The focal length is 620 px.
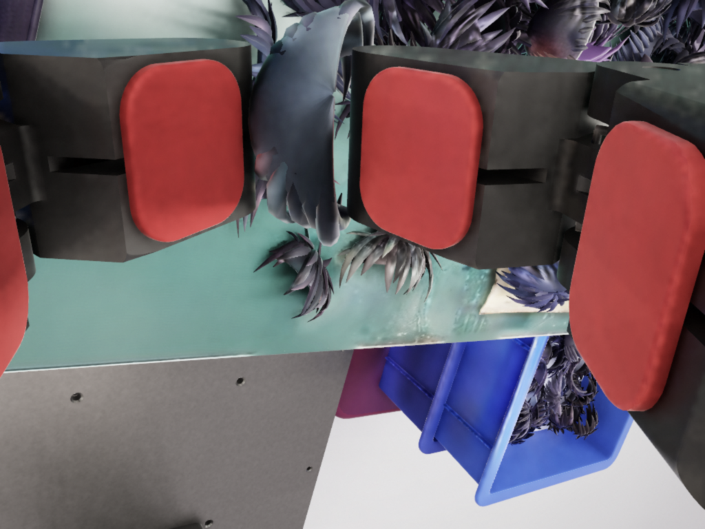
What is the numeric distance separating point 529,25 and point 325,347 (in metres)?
0.242

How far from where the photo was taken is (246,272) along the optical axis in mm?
367

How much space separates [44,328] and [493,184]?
27.3 centimetres

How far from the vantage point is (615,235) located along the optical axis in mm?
80

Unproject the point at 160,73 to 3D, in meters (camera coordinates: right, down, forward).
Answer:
(-0.035, -0.035, 0.112)

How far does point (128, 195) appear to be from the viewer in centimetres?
11.6

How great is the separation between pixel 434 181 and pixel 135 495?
737 mm

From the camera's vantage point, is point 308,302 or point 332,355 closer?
point 308,302

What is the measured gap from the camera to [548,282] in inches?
18.50

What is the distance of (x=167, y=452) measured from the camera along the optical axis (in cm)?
74.0

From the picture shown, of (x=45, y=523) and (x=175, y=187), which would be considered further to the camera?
(x=45, y=523)

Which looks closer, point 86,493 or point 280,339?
point 280,339

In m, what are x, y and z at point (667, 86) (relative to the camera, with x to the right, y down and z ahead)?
(0.043, -0.024, 0.085)

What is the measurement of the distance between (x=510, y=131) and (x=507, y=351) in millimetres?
672

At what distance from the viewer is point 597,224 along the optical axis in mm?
86

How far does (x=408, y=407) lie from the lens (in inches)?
35.26

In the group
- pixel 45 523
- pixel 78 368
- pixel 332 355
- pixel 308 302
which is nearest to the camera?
pixel 308 302

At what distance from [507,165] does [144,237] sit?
0.233 ft

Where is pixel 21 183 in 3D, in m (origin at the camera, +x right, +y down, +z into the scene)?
(-0.059, -0.014, 0.111)

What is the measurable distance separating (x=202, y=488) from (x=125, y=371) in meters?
0.220

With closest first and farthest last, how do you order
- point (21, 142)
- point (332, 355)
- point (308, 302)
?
point (21, 142) < point (308, 302) < point (332, 355)

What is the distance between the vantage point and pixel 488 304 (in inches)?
19.83

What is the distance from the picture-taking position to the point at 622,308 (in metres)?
0.078
